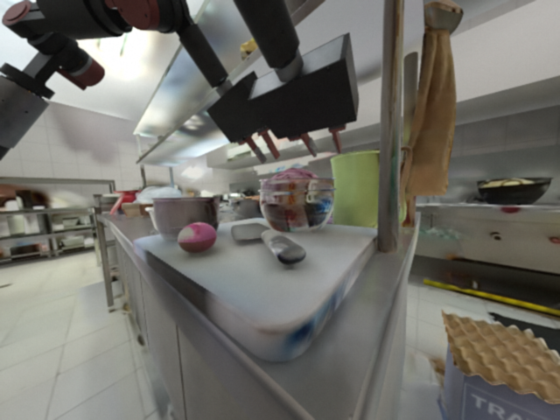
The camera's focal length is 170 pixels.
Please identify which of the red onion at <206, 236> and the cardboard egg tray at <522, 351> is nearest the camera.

The red onion sits closer.

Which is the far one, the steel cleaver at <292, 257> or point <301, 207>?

It would be point <301, 207>.

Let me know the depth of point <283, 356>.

Estimated at 103 millimeters.

